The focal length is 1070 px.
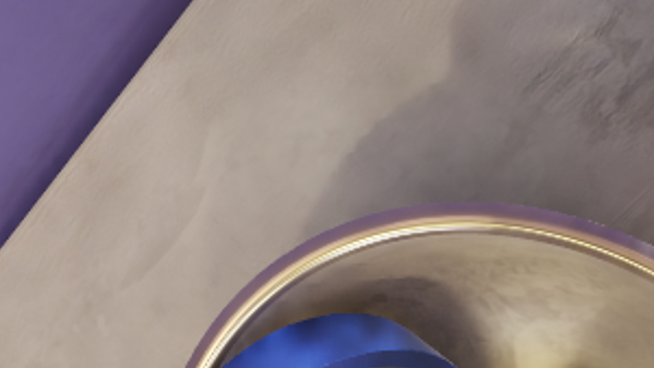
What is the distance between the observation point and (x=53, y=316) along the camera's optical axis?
16.67 inches

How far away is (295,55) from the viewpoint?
1.209 feet

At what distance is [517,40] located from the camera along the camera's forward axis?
33.3 centimetres

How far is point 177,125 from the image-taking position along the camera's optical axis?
1.287 feet

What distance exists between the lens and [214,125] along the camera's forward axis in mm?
385

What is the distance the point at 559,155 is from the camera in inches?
12.93

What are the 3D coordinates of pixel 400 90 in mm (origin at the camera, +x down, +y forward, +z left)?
(-31, 351, -24)

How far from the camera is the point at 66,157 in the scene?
1.462 ft

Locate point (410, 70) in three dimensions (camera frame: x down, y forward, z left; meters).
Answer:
(-0.037, 0.349, -0.027)

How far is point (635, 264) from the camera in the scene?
245 millimetres

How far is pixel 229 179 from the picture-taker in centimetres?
38.3

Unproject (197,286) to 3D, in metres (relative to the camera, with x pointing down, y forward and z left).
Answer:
(0.037, 0.391, 0.048)
